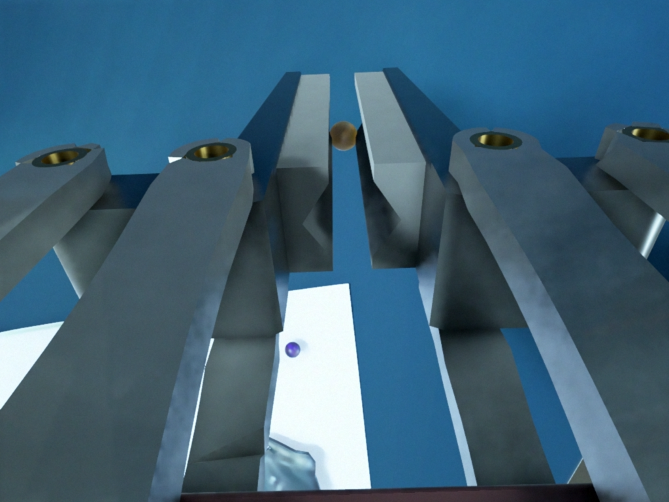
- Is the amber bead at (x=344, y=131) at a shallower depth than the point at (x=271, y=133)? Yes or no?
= No
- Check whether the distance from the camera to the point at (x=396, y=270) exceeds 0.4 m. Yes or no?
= No
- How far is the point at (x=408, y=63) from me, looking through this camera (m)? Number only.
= 0.171
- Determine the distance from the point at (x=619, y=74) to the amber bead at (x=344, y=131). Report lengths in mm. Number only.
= 137
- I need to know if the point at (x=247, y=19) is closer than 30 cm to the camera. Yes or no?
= Yes
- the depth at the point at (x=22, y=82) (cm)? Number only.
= 17.6
